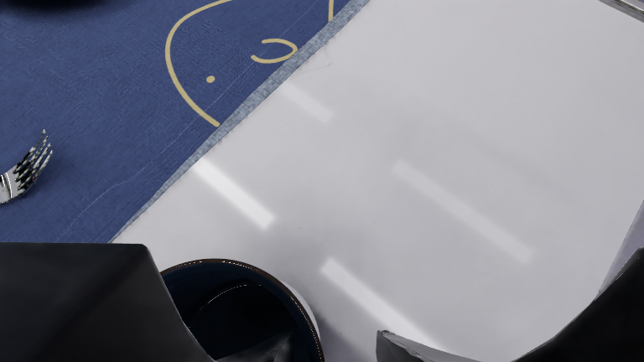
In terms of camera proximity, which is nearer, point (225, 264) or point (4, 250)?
point (4, 250)

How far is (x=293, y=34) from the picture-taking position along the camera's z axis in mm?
264

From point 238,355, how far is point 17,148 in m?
0.268

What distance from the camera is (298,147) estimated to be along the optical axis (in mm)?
230

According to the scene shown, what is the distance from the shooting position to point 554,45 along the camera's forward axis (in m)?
0.260

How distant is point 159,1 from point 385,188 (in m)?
0.265

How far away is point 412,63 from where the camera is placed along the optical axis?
255mm

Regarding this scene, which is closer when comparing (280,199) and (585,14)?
(280,199)

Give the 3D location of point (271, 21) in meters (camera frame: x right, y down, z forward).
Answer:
(-0.045, -0.141, 0.269)

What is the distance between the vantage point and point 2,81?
25.0cm

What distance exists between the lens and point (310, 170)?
224 millimetres

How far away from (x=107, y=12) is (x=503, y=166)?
0.359 meters

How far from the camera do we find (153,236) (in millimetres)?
208

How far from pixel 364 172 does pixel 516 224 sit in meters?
0.109

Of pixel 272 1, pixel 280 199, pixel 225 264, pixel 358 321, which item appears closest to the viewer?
pixel 225 264

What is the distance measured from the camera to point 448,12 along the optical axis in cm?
27.3

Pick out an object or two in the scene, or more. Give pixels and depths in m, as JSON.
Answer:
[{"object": "fork", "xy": [6, 186], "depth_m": 0.217}]

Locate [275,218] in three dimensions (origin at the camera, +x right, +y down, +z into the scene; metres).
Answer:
(-0.032, 0.026, 0.212)
